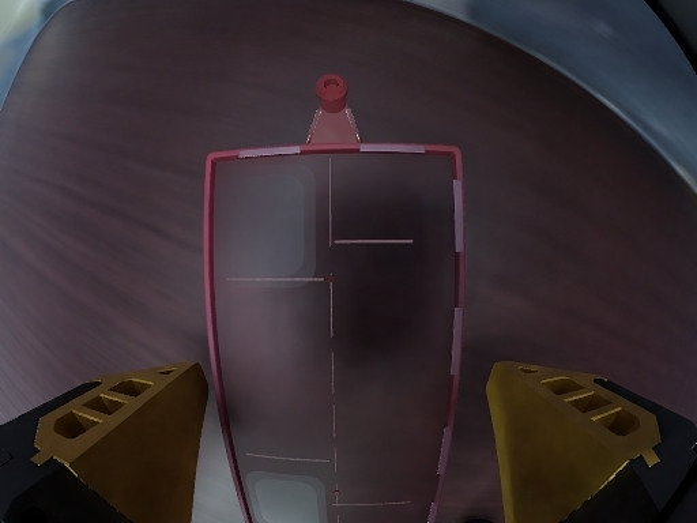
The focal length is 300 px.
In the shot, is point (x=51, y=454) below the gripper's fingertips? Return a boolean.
True.
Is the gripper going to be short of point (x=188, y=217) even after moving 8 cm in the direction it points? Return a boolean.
false
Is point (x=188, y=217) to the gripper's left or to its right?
Left for point (x=188, y=217).
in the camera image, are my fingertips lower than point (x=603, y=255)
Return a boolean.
True.
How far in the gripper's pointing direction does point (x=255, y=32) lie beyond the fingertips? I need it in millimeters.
Point (x=255, y=32): 91 mm.
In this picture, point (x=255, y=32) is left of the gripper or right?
That's left.
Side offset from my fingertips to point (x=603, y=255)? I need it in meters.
0.136 m right to line up with point (x=603, y=255).
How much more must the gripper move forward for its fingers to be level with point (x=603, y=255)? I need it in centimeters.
4.5 cm more.
